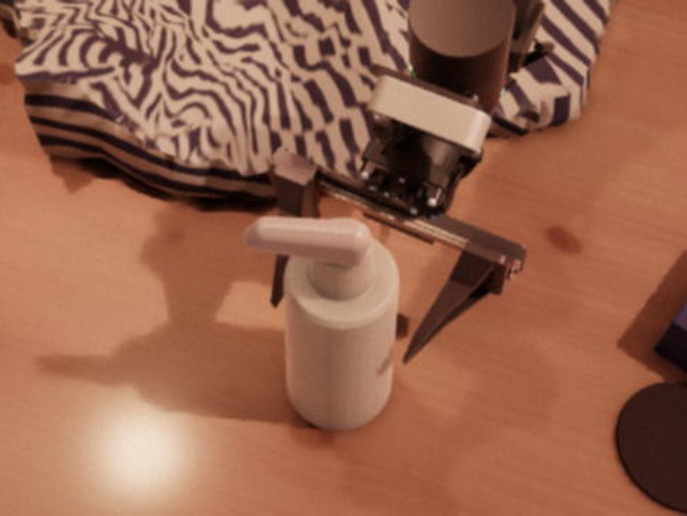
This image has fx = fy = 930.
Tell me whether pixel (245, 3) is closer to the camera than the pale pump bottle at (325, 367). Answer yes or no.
no
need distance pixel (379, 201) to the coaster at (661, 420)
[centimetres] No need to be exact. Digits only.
25
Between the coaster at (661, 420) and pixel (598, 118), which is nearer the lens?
coaster at (661, 420)
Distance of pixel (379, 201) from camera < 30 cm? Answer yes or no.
no
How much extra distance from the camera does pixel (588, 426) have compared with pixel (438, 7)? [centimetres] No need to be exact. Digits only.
9
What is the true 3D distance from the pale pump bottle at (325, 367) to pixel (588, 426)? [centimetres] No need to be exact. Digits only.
20
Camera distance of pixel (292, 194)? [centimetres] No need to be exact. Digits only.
57
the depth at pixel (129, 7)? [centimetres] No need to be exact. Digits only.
78
